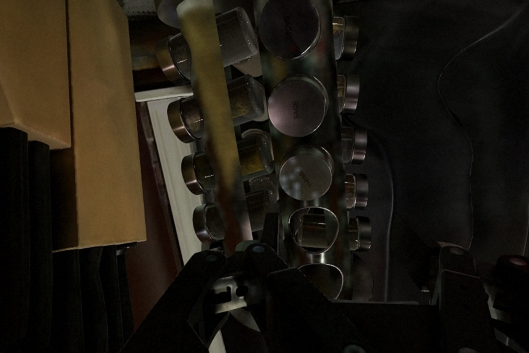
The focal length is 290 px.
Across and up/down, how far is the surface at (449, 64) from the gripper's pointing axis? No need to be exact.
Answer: To line the gripper up with the surface at (449, 64) in its own frame, it should move 24 centimetres right and 11 centimetres up.
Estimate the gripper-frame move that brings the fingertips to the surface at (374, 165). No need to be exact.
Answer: Shift 15 centimetres right, 6 centimetres down and 39 centimetres forward.
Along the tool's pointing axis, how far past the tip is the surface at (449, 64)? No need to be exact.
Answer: Roughly 36 centimetres ahead of the tips.
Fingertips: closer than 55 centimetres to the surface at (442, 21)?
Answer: yep
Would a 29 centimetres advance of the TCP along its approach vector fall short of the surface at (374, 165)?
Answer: yep
